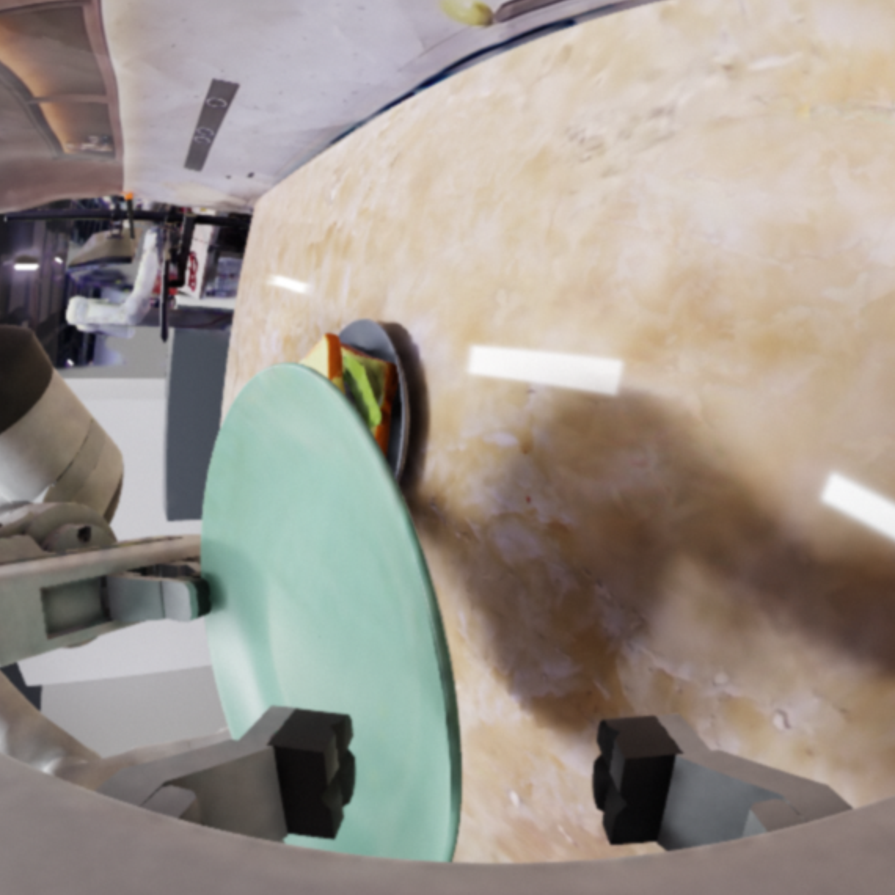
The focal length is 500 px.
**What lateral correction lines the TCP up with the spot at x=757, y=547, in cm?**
10.7cm right

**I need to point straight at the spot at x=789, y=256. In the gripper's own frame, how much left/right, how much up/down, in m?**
0.119m right, 0.138m up

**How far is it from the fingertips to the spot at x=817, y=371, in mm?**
168mm

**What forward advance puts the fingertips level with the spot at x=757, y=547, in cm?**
8.9cm

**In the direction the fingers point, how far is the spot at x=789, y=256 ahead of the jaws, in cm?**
7.3cm

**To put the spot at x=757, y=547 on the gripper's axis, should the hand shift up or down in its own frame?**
up

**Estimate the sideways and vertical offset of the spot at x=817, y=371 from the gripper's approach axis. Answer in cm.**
12.3cm right, 9.1cm up

